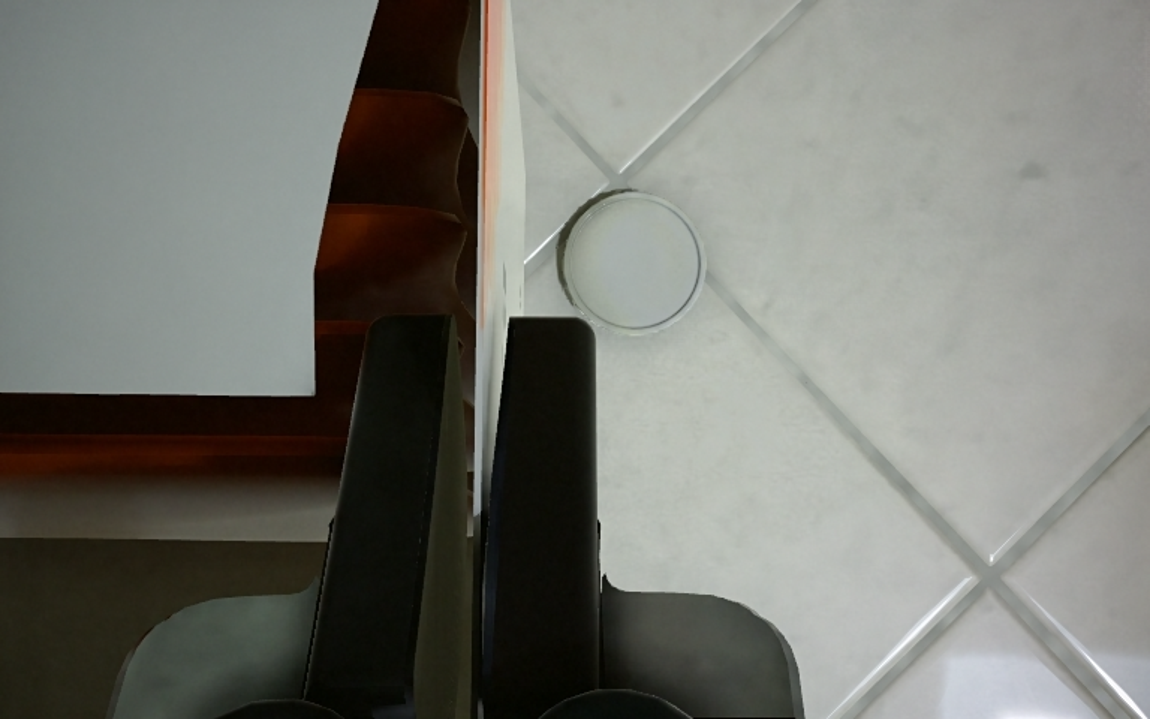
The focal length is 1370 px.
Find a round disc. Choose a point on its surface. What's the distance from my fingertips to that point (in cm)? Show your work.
Where the fingertips would meet: pixel (484, 411), depth: about 11.7 cm
Round disc: pixel (625, 258), depth: about 27.2 cm
Ahead = object depth - fingertip depth = 27.2 - 11.7 = 15.5 cm
Right of the fingertips: about 1.8 cm
Down from the fingertips: about -2.4 cm
Straight-line distance = sqrt(ahead^2 + right^2 + down^2) = sqrt(15.5^2 + 1.8^2 + (-2.4)^2) = 15.8 cm
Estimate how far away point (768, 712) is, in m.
0.084
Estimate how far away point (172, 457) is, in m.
0.112
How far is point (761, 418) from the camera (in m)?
0.275
